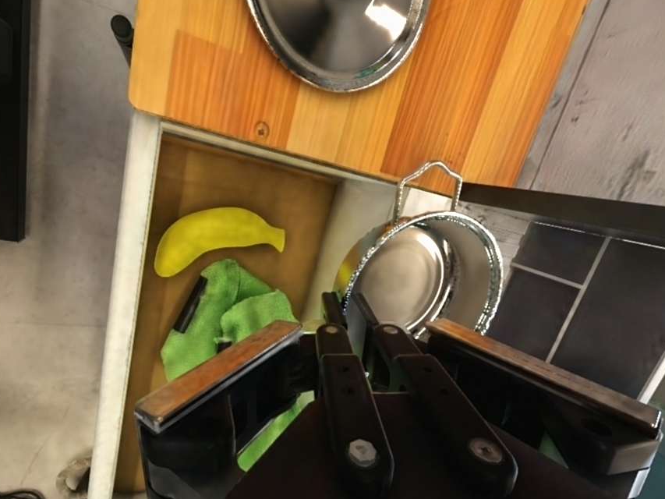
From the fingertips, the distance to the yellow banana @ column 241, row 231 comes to 10.5 cm.
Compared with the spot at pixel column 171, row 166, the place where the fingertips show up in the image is lower.
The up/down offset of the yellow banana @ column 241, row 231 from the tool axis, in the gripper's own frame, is 2.1 cm up.
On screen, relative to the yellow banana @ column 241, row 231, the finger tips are lower.
